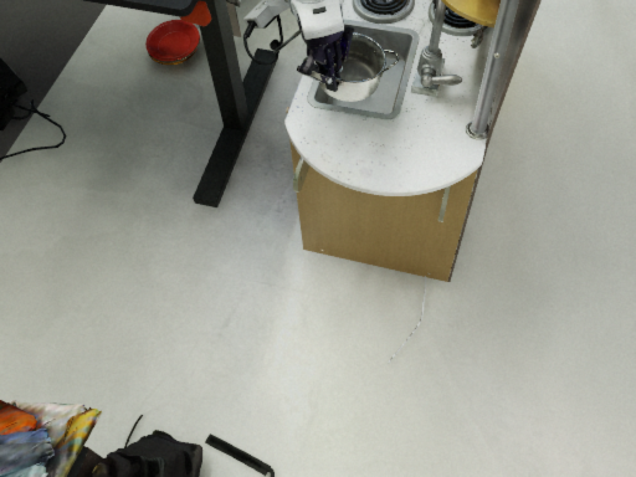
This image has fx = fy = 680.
Of the silver pot at column 359, row 65 and the spot at column 377, row 224, the more remote from the camera is the spot at column 377, row 224.
Subtracting the depth of the faucet at column 436, row 27 from that of the red dish at column 163, row 40 gives 3 feet.
The tap lever at column 430, row 76 has a depth from the camera of 4 feet.
From the red dish at column 163, row 40 to the silver pot at column 359, row 65 it is 4 feet.
